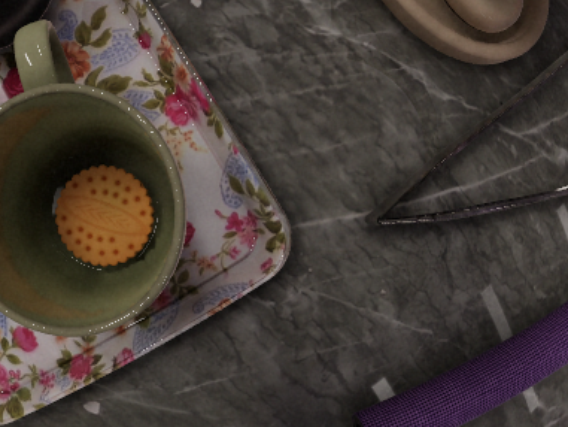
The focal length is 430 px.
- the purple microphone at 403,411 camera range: 0.225 m
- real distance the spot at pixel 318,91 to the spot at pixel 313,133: 0.025 m
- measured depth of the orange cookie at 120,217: 0.196 m
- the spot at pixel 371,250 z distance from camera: 0.248 m
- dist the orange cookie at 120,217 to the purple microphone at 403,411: 0.189 m
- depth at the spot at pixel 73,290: 0.182 m
